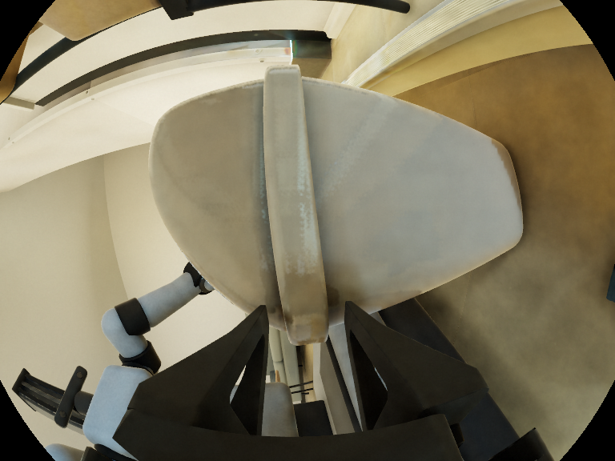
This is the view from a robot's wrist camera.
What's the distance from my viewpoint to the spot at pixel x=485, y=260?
16.4 centimeters
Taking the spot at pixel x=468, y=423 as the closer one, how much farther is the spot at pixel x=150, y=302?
29.7 centimeters
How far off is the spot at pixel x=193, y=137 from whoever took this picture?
11.7 centimeters
